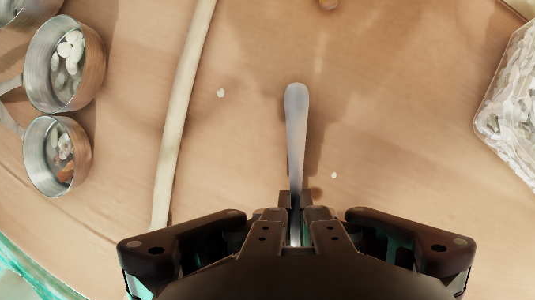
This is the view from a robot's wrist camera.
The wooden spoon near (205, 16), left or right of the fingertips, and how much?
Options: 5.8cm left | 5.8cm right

5.8cm left

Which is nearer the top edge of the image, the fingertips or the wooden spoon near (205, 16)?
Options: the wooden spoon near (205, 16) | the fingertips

the wooden spoon near (205, 16)

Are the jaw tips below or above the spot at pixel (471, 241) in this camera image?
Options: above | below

above

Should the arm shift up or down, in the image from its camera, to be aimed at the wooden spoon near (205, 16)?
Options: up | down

up

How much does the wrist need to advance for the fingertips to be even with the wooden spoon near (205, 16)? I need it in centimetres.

1.0cm

